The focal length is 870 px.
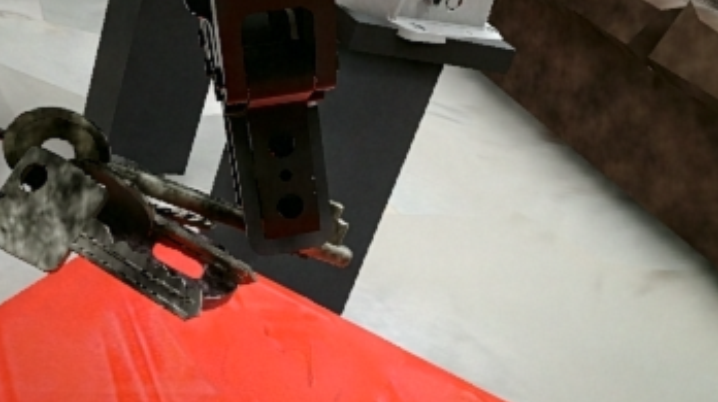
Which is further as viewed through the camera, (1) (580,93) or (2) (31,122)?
(1) (580,93)

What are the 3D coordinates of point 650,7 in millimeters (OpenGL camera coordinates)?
(637, 423, -1902)

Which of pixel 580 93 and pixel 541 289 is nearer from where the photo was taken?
pixel 541 289

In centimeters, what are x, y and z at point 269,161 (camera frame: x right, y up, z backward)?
(-2.2, 0.9, -20.8)

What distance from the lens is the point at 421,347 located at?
4.031 ft

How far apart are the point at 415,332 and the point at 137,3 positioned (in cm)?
62.4

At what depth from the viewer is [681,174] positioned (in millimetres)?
1848

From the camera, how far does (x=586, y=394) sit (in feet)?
4.16

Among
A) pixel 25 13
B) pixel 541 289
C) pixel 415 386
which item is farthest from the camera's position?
pixel 25 13

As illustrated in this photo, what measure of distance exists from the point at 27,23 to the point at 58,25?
67 millimetres

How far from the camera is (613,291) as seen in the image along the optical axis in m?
1.60

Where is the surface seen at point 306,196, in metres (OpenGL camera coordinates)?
(-0.013, 0.001, -0.213)

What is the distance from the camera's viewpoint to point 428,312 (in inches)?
51.86

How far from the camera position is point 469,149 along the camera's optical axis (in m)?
2.01

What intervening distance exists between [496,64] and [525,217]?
35.54 inches

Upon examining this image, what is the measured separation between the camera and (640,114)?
6.420 ft

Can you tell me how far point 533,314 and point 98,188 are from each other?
1284 mm

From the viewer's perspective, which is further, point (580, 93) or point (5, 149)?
point (580, 93)

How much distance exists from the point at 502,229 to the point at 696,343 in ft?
1.30

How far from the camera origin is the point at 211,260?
0.21 metres

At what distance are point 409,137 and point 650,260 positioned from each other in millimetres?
1046

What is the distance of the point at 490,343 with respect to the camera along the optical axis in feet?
4.27

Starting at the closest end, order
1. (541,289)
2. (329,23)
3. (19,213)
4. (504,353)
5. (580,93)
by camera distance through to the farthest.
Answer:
(329,23), (19,213), (504,353), (541,289), (580,93)
